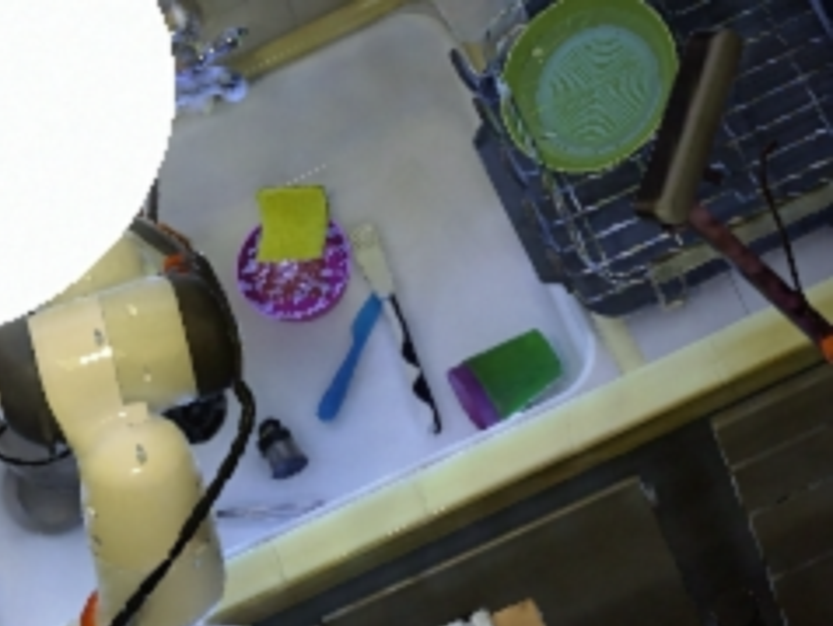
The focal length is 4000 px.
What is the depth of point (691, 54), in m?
3.364
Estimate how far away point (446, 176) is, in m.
4.216
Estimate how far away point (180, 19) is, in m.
4.000
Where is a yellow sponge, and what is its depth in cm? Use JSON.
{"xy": [299, 236], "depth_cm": 418.1}
